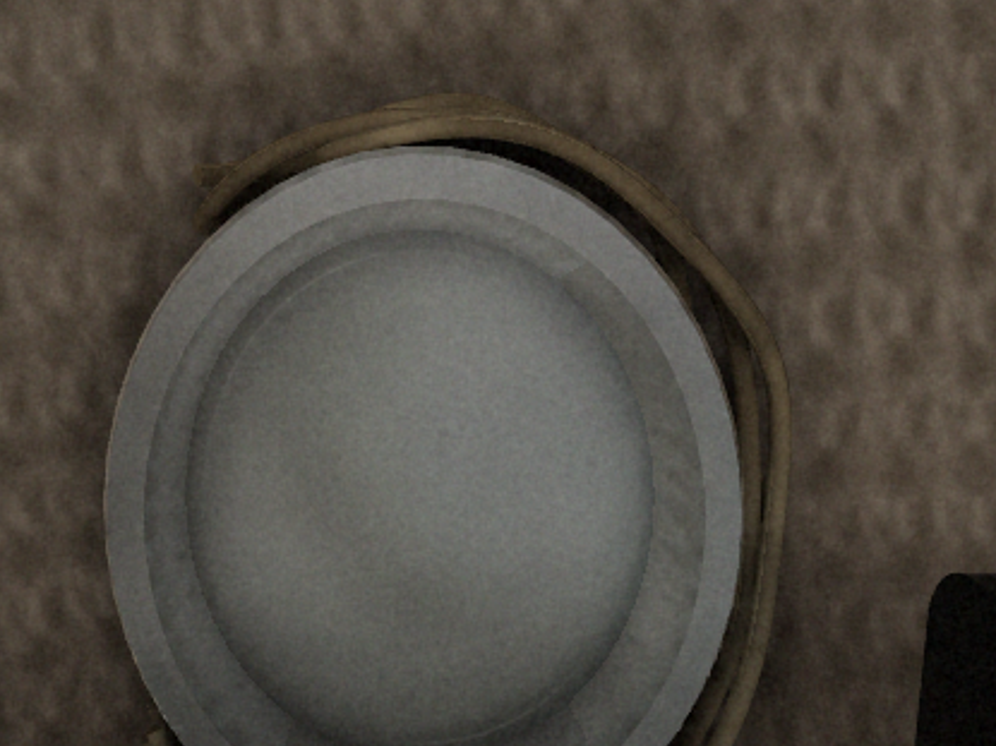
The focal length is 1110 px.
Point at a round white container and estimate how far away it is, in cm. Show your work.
Position in the image: (330, 380)
Edge pixels: (111, 434), (792, 434)
Apparent size = 792 − 111 = 681 px
Real size ≈ 6.5 cm
Distance = focal length × real size ÷ apparent size = 1110 × 6.5 ÷ 681 = 10.6 cm
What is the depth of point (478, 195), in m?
0.100
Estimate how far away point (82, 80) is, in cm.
11.1
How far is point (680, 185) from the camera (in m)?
0.113
